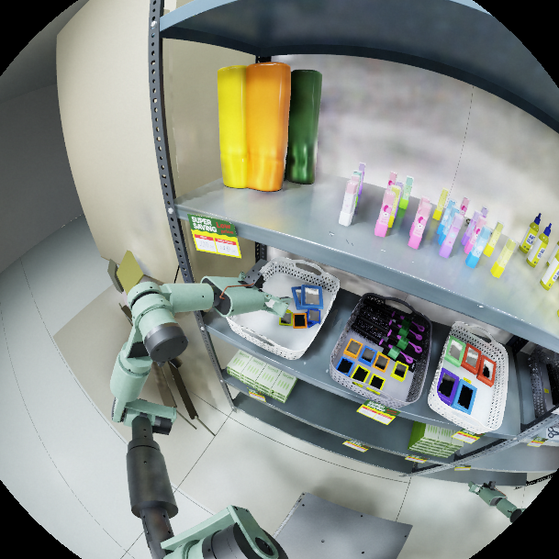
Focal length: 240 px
the grey basket seen at [399, 396] / the dark green cylinder seen at [307, 118] distance (centimetres): 71.3
lens-to-grey basket seen at [399, 396] distance (centimetres): 51.5
closer to camera (the white basket seen at [483, 405] vs the orange cylinder seen at [273, 85]): orange cylinder
the spot at pixel [337, 41] distance from lens (centimetres): 34.4
sensor-to-dark green cylinder seen at [307, 118] distance (centimetres): 42.1
which farther the spot at pixel [510, 358] or the spot at pixel [172, 378]: spot at pixel [172, 378]
the spot at pixel [413, 443] range from camera (centimetres): 65.7
depth of the spot at pixel [368, 31] (centimetres): 25.1
